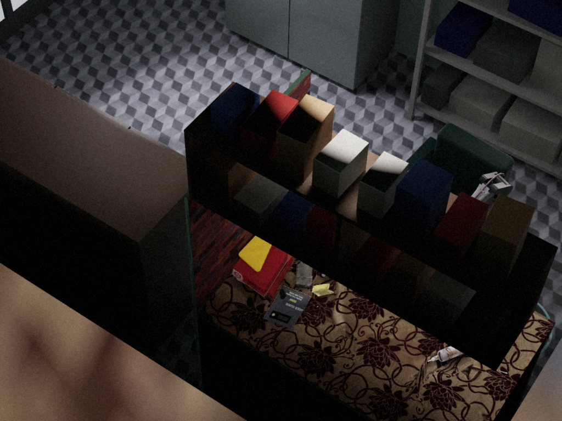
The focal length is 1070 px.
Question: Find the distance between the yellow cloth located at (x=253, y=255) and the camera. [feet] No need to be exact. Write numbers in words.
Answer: fifteen feet

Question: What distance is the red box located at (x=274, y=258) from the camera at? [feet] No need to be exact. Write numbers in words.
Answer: fifteen feet

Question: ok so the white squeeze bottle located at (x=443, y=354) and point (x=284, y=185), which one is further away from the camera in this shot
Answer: the white squeeze bottle located at (x=443, y=354)

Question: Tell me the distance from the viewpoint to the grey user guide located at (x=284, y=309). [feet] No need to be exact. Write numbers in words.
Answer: fifteen feet

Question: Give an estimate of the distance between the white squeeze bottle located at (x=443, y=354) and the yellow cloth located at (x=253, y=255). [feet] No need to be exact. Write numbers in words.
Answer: three feet

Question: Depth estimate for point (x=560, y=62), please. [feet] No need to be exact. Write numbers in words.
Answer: seventeen feet

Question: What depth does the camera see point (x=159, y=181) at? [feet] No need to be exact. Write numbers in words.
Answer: fifteen feet

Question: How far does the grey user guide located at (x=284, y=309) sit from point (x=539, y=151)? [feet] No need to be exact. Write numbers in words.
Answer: six feet

